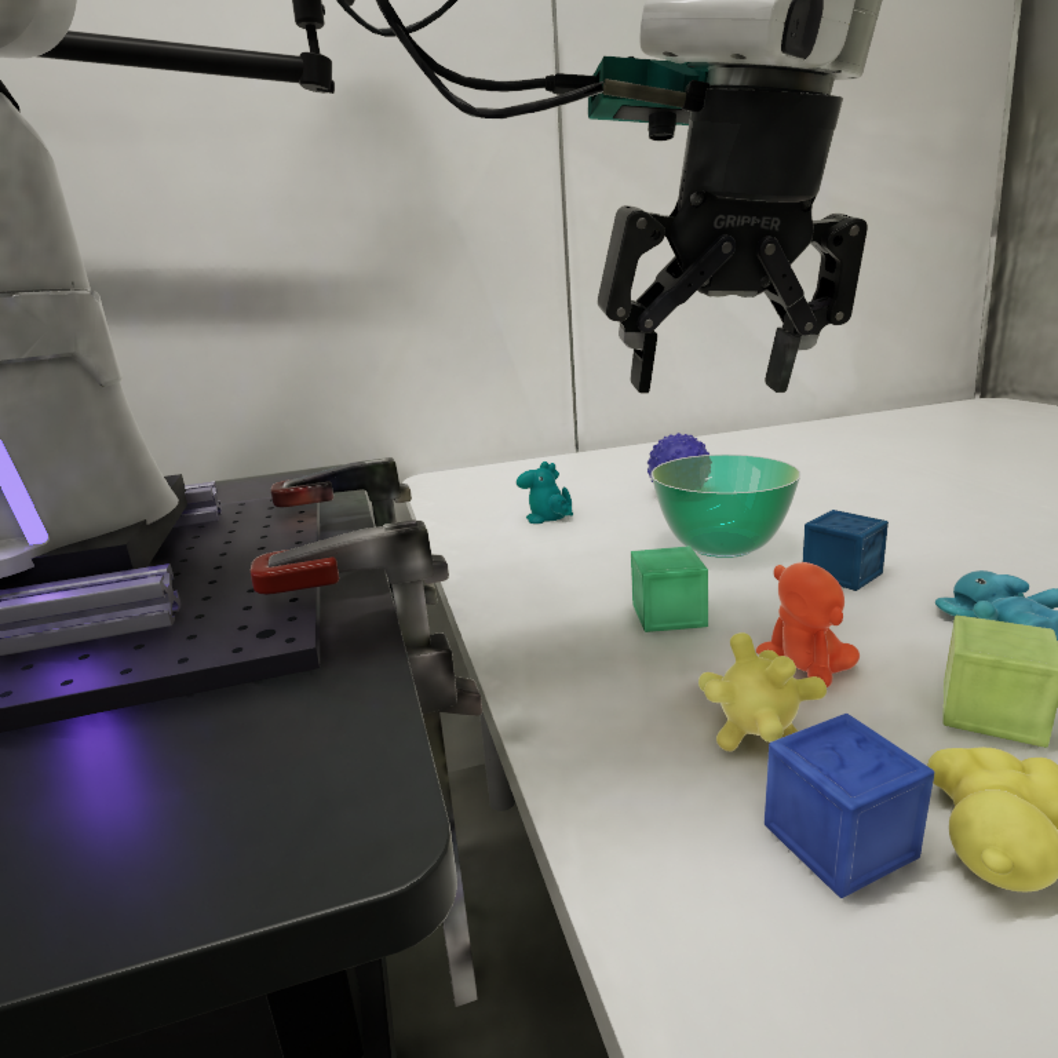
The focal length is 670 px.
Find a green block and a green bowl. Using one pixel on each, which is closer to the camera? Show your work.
Green block: at (668, 604), depth ≈ 56.3 cm
Green bowl: at (715, 485), depth ≈ 78.3 cm
Depths: 56.3 < 78.3
Answer: green block
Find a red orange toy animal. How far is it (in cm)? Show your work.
Pixel: (810, 583)
Edges: (804, 670), (825, 570)
Size in the image = √((825 − 804)² + (670 − 570)²) = 102 px
Real size ≈ 7.7 cm
Depth = focal length × real size ÷ size in the image = 670 × 7.7 ÷ 102 = 50.6 cm
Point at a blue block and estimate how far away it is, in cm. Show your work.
Pixel: (834, 799)
Edges: (793, 854), (896, 746)
Size in the image = √((896 − 793)² + (854 − 746)²) = 149 px
Real size ≈ 7.5 cm
Depth = focal length × real size ÷ size in the image = 670 × 7.5 ÷ 149 = 33.7 cm
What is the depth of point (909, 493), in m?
0.859
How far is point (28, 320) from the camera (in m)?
0.363
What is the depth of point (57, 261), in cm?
37.8
